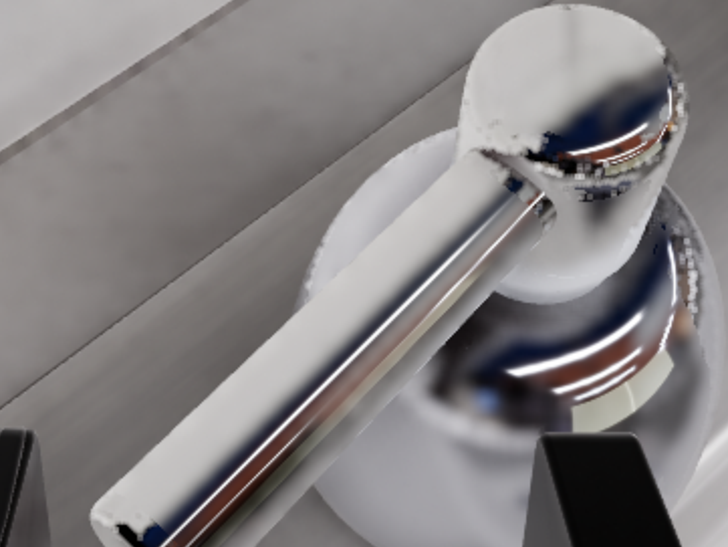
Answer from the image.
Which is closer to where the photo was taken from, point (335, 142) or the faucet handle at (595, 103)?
The faucet handle at (595, 103).
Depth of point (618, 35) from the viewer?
0.128 metres.
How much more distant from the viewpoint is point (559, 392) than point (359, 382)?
0.029 metres.
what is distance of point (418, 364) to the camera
0.119 metres.
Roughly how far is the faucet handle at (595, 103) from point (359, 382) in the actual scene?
0.034 metres.
